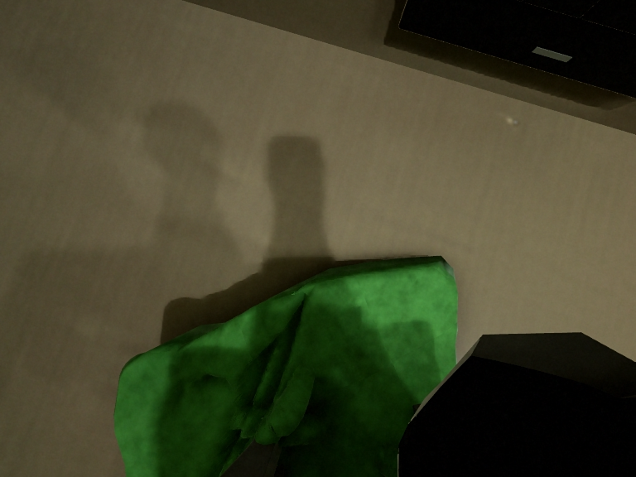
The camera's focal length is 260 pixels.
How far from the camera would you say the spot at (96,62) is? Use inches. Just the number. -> 5.8
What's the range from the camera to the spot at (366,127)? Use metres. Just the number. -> 0.145
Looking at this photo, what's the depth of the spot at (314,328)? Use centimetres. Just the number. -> 10.6
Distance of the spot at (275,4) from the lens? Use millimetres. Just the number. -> 135
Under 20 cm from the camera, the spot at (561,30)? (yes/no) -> yes
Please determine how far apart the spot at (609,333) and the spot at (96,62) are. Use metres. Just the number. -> 0.312
